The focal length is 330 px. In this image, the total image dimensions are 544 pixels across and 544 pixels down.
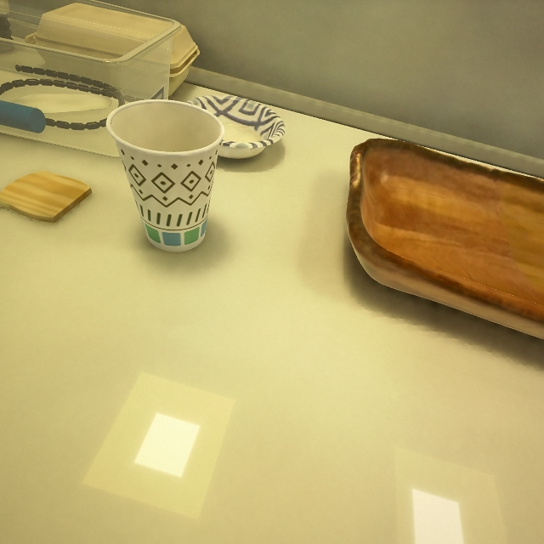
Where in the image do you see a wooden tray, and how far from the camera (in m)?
[477,257], 0.380 m

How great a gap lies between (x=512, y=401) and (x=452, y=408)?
59mm

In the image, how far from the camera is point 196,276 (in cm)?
30.9

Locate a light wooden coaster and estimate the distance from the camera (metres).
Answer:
(44, 187), 0.343 metres

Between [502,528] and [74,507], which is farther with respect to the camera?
[502,528]

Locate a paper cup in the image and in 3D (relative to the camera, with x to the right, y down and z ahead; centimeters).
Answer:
(164, 167), at (-8.0, -7.7, 24.2)

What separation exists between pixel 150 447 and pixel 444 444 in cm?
21.0

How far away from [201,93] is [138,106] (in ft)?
1.154

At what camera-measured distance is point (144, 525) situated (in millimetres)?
185

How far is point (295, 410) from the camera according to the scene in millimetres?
242

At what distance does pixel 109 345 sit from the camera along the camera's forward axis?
0.251 metres

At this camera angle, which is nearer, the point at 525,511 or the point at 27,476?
the point at 27,476

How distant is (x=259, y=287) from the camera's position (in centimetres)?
31.2

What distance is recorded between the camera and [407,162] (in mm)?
434

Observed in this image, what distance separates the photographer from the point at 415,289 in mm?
305

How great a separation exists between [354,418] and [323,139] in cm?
44.1

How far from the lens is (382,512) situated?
208 mm

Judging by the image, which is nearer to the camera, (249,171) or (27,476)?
(27,476)

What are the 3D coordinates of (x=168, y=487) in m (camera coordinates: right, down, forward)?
(-0.063, 0.131, 0.199)

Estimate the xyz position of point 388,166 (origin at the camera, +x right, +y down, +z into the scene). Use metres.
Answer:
(0.153, -0.140, 0.431)
